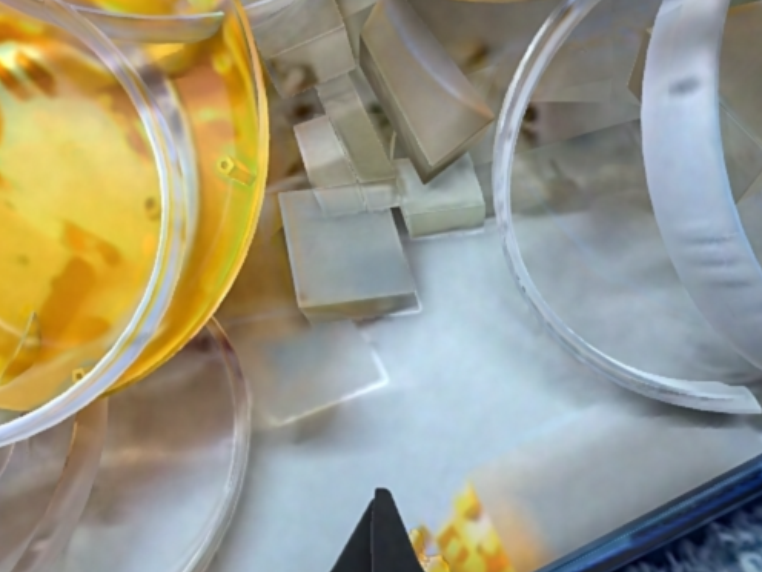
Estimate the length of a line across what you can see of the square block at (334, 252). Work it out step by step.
True size: about 5.7 cm
Edges: (290, 261), (400, 241)
Size in pixels = sqrt((400 - 290)^2 + (261 - 241)^2) = 112 px
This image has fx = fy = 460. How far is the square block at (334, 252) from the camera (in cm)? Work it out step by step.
Distance from the camera = focal length * true size / size in pixels = 460 * 5.7 / 112 = 23.4 cm
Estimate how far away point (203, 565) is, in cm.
19.8
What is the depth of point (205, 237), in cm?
18.8
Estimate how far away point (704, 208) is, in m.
0.133
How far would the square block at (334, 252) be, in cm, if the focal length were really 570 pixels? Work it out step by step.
Distance from the camera = focal length * true size / size in pixels = 570 * 5.7 / 112 = 29.0 cm
